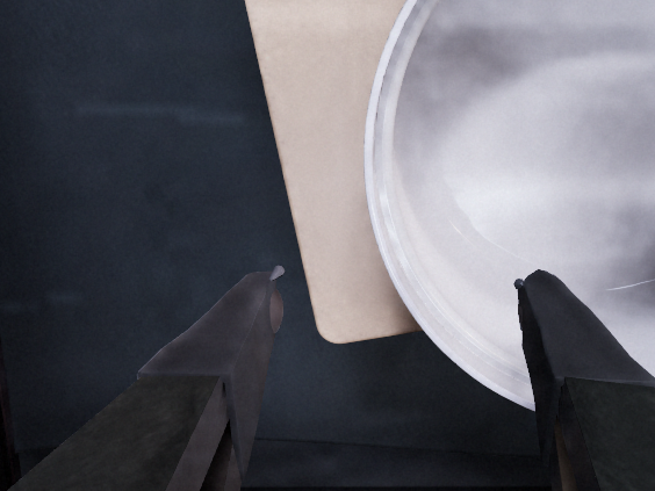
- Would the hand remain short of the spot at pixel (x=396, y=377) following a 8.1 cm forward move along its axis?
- Yes
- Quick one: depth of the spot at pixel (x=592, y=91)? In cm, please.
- 19.9 cm
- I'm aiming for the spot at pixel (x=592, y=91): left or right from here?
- Right
